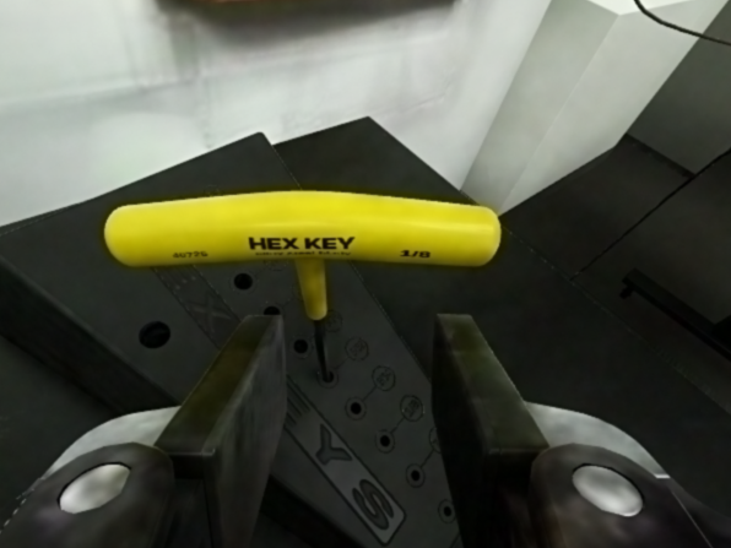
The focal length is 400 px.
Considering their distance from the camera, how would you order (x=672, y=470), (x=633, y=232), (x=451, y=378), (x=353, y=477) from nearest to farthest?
(x=451, y=378) → (x=353, y=477) → (x=672, y=470) → (x=633, y=232)

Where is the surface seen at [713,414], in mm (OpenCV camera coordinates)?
(181, 72, 218)

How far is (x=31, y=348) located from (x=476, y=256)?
0.601ft

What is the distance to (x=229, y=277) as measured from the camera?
168mm

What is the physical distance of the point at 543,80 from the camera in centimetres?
99.5

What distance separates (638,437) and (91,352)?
24.2 centimetres

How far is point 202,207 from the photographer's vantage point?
0.077 meters

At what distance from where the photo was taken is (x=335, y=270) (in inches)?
7.36

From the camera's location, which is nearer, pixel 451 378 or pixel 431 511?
pixel 451 378

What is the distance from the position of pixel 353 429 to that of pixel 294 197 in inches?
4.25

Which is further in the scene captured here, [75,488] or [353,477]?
[353,477]

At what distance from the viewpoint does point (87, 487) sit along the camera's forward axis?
0.036 metres

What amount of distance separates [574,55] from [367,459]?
3.542ft

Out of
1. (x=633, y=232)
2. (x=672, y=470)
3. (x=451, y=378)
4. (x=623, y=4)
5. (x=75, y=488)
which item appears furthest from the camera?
(x=633, y=232)

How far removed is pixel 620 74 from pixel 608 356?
1.209 m

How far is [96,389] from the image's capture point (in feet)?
0.529

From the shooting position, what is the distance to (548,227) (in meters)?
1.454

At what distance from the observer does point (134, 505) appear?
3.4 cm

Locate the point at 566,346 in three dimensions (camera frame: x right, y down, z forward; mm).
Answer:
(110, 39, 226)

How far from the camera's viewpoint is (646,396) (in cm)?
21.7

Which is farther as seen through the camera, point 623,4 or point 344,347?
point 623,4

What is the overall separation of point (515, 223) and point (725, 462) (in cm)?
130.9

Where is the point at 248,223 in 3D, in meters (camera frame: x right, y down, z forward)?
(-0.022, -0.010, 0.075)
